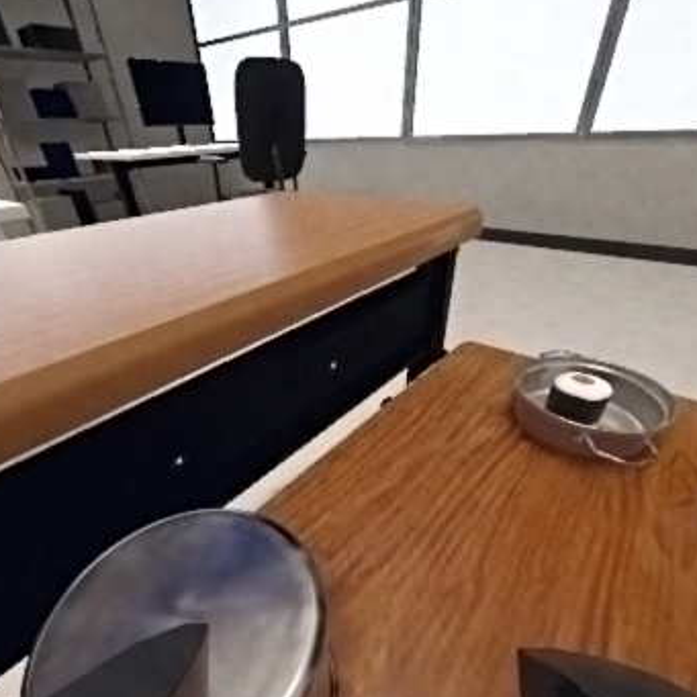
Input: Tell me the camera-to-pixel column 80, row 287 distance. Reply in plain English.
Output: Its depth is about 203 mm.
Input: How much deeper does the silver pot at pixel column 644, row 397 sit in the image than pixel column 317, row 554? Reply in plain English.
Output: Approximately 104 mm.
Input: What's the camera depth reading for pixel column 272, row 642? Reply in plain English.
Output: Maybe 96 mm.
